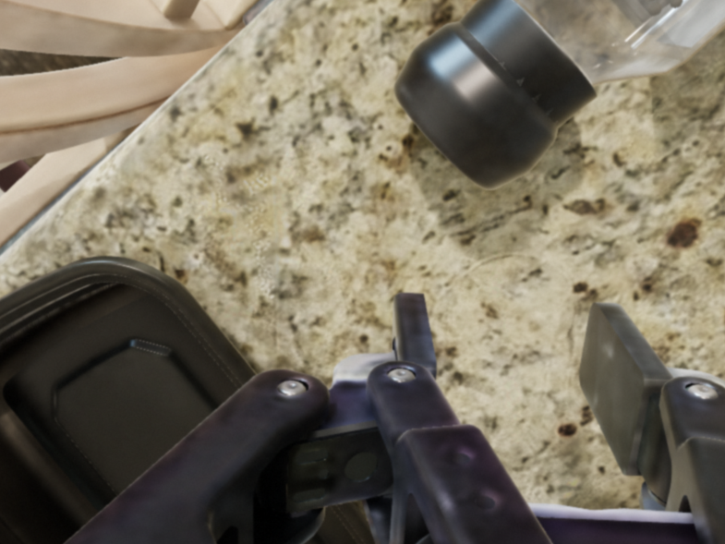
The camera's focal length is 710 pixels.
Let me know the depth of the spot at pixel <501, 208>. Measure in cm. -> Approximately 26.3 cm.
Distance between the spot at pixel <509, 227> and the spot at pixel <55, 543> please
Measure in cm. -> Around 23.8 cm, point to point.
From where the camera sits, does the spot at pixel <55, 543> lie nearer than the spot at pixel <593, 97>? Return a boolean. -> false
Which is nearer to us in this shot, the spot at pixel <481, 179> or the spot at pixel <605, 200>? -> The spot at pixel <481, 179> is nearer the lens.
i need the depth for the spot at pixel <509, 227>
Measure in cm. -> Close to 26.5 cm.
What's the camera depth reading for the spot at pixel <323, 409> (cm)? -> It's 11.6 cm away.
